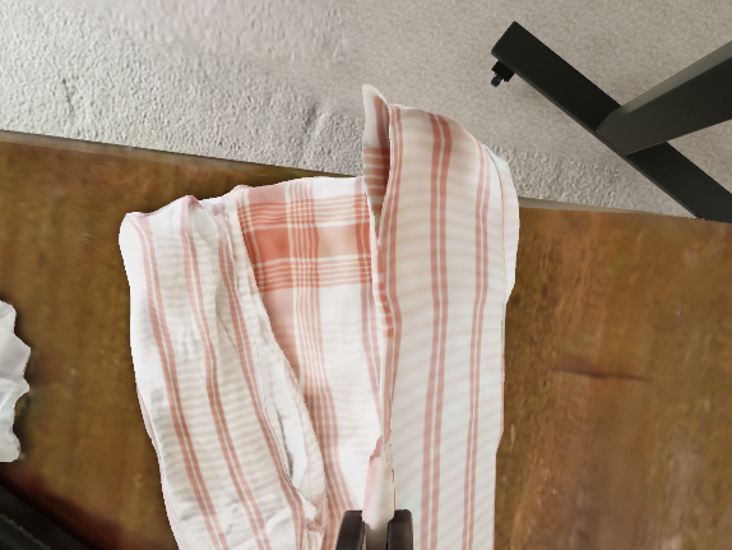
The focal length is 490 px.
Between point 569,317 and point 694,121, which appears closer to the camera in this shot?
point 569,317

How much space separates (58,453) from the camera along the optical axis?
14.18 inches

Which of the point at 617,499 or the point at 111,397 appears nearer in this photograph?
the point at 617,499

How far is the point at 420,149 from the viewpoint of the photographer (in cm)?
16.1

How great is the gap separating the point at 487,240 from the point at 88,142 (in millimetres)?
282

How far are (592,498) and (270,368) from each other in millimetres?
230

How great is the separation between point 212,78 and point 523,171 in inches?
29.24

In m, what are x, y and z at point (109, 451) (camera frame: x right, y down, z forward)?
(-0.173, 0.118, 0.356)

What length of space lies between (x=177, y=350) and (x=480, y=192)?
237mm

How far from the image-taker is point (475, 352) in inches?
7.77

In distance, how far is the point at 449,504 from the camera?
0.619 ft

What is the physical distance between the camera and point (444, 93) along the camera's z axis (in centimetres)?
106.5

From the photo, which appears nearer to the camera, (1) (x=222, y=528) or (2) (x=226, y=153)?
(1) (x=222, y=528)

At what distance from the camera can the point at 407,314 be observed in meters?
0.154

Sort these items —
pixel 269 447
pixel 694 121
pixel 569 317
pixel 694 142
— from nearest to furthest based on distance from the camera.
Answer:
pixel 569 317 < pixel 269 447 < pixel 694 121 < pixel 694 142

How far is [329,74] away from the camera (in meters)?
1.091

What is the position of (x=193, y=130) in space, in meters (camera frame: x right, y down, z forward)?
(-0.395, -0.335, 1.142)

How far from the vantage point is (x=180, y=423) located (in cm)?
34.0

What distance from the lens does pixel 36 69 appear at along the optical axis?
1.169 metres

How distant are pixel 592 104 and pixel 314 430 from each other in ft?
2.955

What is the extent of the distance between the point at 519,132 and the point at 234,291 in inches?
35.83

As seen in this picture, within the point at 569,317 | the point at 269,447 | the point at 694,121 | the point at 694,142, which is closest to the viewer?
the point at 569,317

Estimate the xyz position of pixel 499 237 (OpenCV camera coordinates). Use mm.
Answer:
(57, -16, 204)
